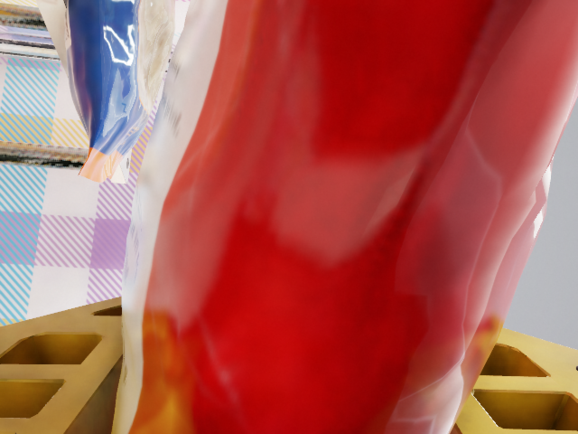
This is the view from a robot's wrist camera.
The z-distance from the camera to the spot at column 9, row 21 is 58.5 cm.
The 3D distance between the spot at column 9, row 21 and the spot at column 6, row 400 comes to 63.2 cm.
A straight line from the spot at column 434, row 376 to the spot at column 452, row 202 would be 1.4 cm long.
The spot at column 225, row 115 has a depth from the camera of 3.5 cm.
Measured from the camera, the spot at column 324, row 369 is 3.7 cm away.
